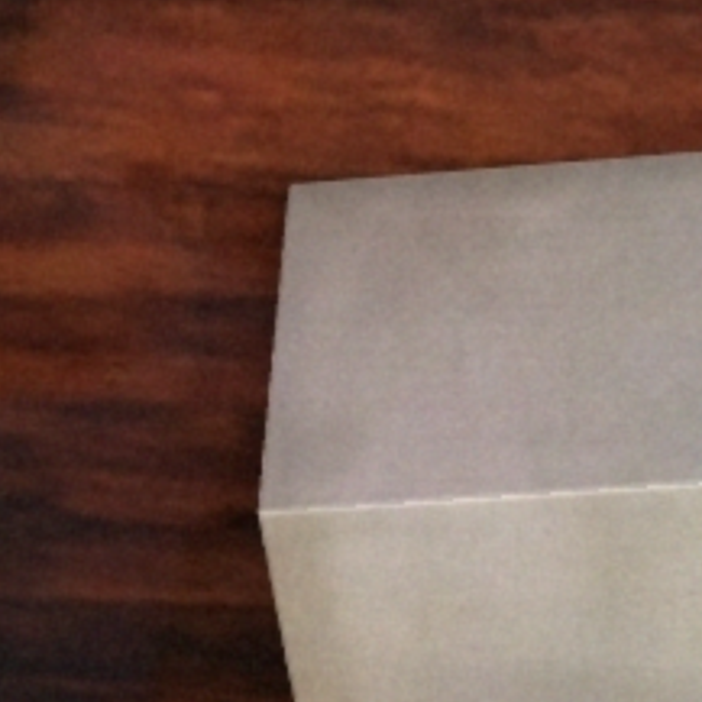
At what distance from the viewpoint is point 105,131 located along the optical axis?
190 mm

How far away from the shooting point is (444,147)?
190mm

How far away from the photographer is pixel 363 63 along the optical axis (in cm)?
18.3

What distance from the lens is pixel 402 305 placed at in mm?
171

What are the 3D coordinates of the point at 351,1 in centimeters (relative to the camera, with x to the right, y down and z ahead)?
(0.0, -4.0, 17.9)

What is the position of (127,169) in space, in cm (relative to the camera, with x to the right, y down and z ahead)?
(-2.8, -2.3, 19.3)

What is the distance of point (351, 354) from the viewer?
16.5cm

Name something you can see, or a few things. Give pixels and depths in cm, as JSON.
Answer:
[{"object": "wooden block", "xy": [535, 454], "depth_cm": 15.0}]

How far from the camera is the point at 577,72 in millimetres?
184

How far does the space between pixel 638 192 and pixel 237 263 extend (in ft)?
0.17

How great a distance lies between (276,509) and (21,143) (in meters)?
0.07

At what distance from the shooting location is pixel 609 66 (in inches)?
7.21

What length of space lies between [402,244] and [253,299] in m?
0.03

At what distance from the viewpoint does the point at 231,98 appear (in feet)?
0.61
